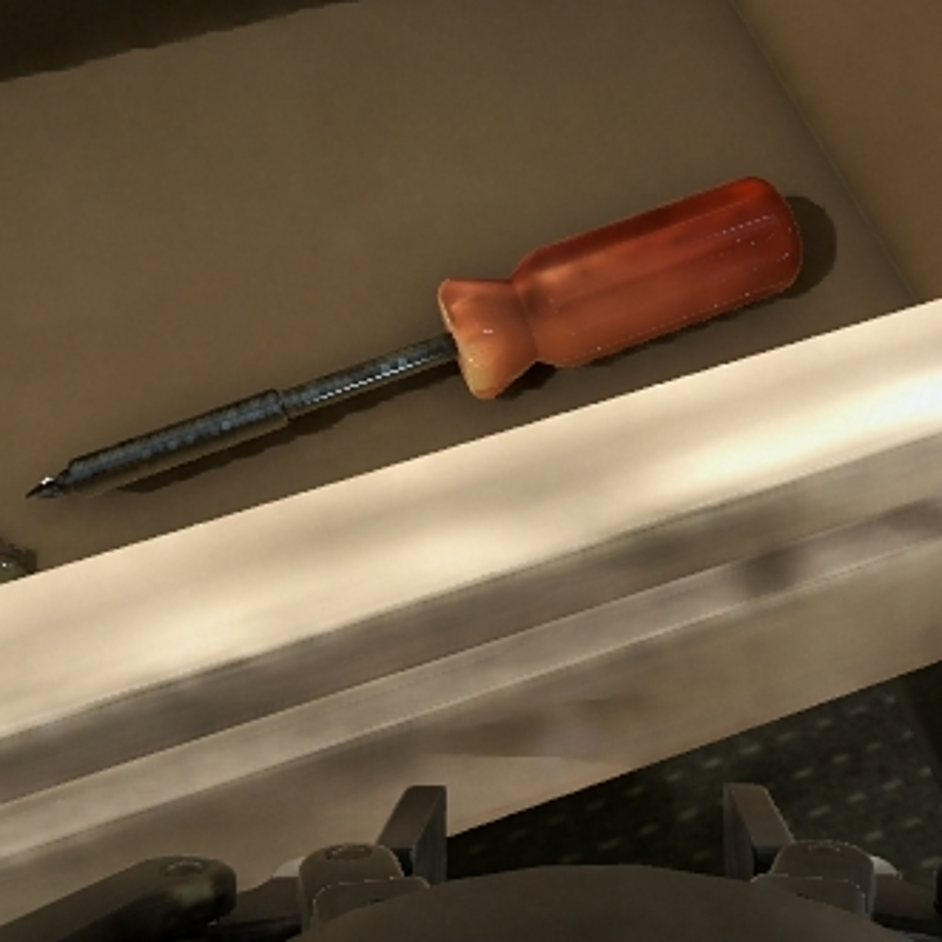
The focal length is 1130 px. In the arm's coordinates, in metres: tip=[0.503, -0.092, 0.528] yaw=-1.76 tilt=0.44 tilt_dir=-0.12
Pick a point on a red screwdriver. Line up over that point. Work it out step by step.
Red screwdriver: at (641, 277)
Spot straight below the gripper: below the image
Error right in the image ≈ 0.013 m
Error up in the image ≈ 0.127 m
Image right, in the arm's axes = (cos(yaw), sin(yaw)) = (cos(-1.76), sin(-1.76)) = (-0.188, -0.982)
Image up, in the arm's axes = (-sin(yaw), cos(yaw)) = (0.982, -0.188)
Move = error right × image right + error up × image up = 0.013 × (-0.188, -0.982) + 0.127 × (0.982, -0.188) = (0.122, -0.037) m
Goal = tip + move = (0.503, -0.092) + (0.122, -0.037) = (0.625, -0.129) m
Length of the move = √(0.122² + (-0.037)²) = 0.127 m
Already lined up (within 0.02 m)? 0.127 ≥ 0.02, so no
